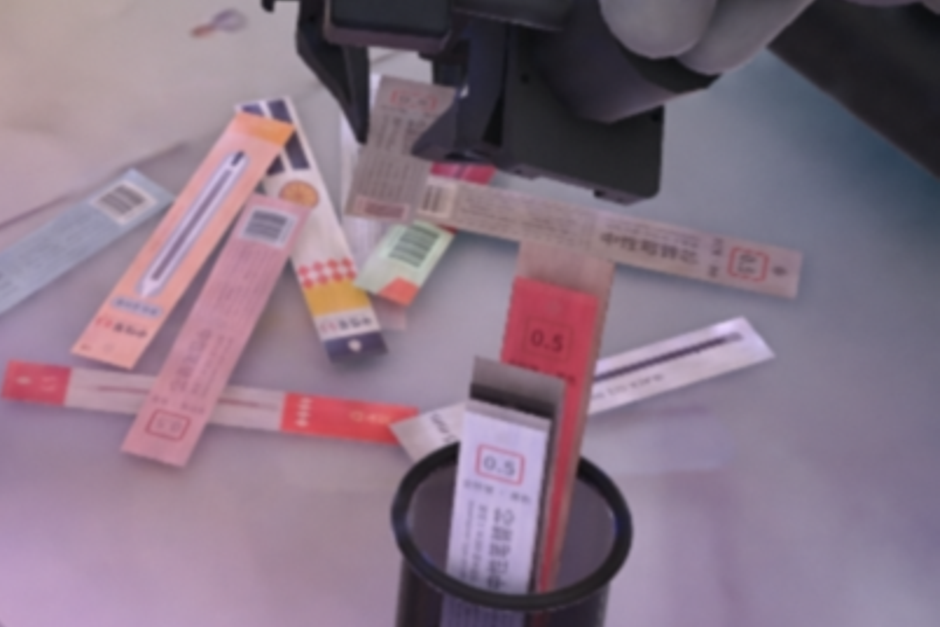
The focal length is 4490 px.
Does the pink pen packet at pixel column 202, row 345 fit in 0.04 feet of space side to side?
No.
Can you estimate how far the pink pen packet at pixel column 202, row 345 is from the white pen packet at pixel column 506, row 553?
The Euclidean distance from the white pen packet at pixel column 506, row 553 to the pink pen packet at pixel column 202, row 345 measures 0.9 feet.
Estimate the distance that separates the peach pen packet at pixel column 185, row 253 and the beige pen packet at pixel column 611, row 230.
Between the peach pen packet at pixel column 185, row 253 and the beige pen packet at pixel column 611, row 230, the distance is 0.6 feet.
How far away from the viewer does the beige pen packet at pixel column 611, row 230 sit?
The depth of the beige pen packet at pixel column 611, row 230 is 6.4 feet.
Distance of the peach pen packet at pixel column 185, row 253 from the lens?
Seen from the camera, the peach pen packet at pixel column 185, row 253 lies at a depth of 6.4 feet.
